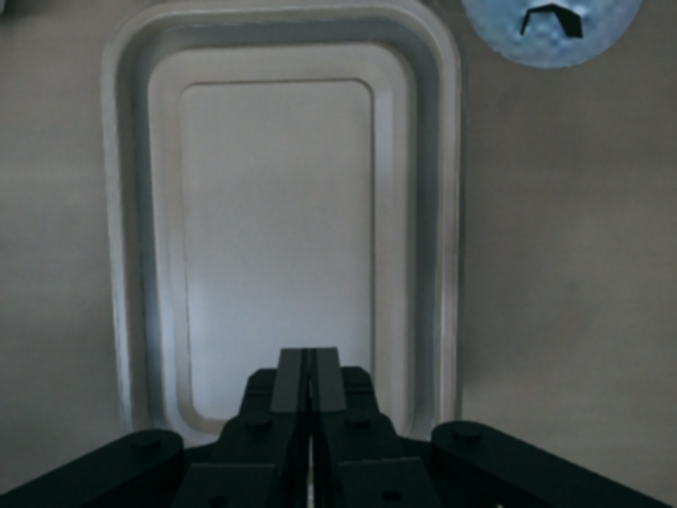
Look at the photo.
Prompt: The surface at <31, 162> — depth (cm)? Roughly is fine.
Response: 28 centimeters

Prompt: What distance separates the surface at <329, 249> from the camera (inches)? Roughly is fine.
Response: 8 inches

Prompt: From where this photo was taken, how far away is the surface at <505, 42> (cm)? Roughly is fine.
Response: 27 centimeters

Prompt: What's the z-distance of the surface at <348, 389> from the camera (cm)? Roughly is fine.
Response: 14 centimeters

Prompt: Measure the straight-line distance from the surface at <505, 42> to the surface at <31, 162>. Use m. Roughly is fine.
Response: 0.21 meters

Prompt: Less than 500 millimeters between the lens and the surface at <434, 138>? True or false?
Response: true

